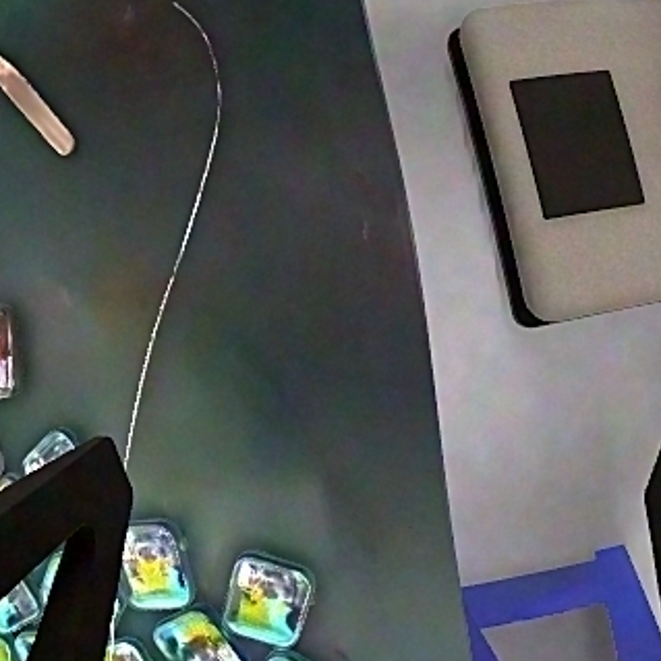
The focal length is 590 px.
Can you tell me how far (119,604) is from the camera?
9.77 inches

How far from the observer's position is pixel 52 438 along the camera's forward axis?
0.821ft

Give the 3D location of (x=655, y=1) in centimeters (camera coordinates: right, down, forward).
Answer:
(46.5, -51.6, 70.6)

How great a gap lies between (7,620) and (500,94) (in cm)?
78.4

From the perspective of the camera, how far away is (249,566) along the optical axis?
241mm

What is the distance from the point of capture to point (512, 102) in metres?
0.735

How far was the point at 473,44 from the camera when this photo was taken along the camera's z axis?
0.753 metres

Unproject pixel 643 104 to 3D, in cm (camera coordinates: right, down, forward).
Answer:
(42.5, -33.1, 71.2)

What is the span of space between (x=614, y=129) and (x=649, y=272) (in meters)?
0.203

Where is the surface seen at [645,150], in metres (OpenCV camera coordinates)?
(0.424, -0.262, 0.715)

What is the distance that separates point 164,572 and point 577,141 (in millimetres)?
718

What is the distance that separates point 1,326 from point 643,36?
0.865 metres

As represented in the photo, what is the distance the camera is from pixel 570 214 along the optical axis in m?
0.726

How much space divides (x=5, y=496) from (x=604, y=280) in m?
0.779

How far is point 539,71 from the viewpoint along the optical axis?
72.9cm

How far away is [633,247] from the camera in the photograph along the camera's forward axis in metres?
0.721

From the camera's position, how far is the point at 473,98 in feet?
2.713

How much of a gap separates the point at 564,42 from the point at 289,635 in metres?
0.803
